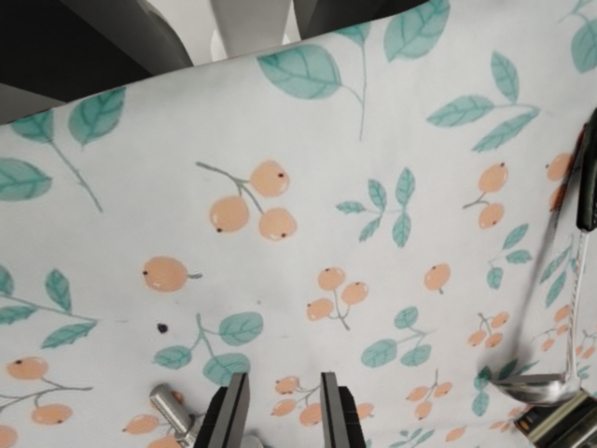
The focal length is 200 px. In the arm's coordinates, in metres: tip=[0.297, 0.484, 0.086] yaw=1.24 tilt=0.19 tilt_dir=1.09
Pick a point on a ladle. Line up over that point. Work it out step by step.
Ladle: pixel (560, 385)
Going straight down, the gripper lands at: (275, 319)
Gap right in the image ≈ 0.234 m
Gap up in the image ≈ -0.071 m
Image right, in the arm's axes = (cos(yaw), sin(yaw)) = (cos(1.24), sin(1.24)) = (0.325, 0.946)
Image up, in the arm's axes = (-sin(yaw), cos(yaw)) = (-0.946, 0.325)
Move = gap right × image right + gap up × image up = 0.234 × (0.325, 0.946) + (-0.071) × (-0.946, 0.325) = (0.143, 0.198) m
Goal = tip + move = (0.297, 0.484) + (0.143, 0.198) = (0.440, 0.682) m
Distance to move = √(0.143² + 0.198²) = 0.244 m
Lined up before the move (within 0.02 m)? 0.244 ≥ 0.02, so no
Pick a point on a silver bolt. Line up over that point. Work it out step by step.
Silver bolt: pixel (161, 397)
Going straight down, the gripper lands at: (275, 319)
Gap right in the image ≈ -0.080 m
Gap up in the image ≈ -0.044 m
Image right, in the arm's axes = (cos(yaw), sin(yaw)) = (cos(1.24), sin(1.24)) = (0.325, 0.946)
Image up, in the arm's axes = (-sin(yaw), cos(yaw)) = (-0.946, 0.325)
Move = gap right × image right + gap up × image up = -0.080 × (0.325, 0.946) + (-0.044) × (-0.946, 0.325) = (0.016, -0.090) m
Goal = tip + move = (0.297, 0.484) + (0.016, -0.090) = (0.313, 0.394) m
Distance to move = √(0.016² + (-0.090)²) = 0.091 m
Lined up before the move (within 0.02 m)? 0.091 ≥ 0.02, so no
